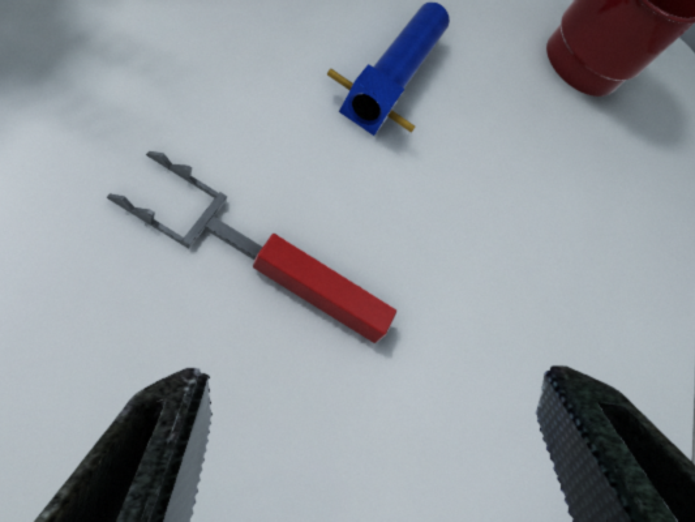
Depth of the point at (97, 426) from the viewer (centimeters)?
About 27.5 cm

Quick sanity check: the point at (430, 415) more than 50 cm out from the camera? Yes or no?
No

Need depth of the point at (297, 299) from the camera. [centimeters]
About 33.6 cm

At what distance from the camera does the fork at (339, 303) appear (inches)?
About 12.8 in

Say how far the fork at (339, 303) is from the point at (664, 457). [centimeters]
About 25.0 cm

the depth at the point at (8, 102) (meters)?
About 0.328 m

